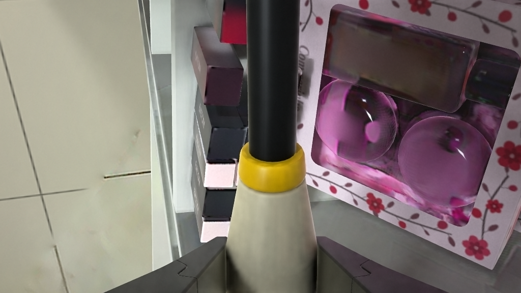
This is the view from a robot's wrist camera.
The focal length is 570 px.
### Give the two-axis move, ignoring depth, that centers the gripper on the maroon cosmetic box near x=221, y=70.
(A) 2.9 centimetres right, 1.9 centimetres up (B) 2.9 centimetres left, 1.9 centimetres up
B

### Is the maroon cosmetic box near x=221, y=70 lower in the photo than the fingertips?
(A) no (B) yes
A

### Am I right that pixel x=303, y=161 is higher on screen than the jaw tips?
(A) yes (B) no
A

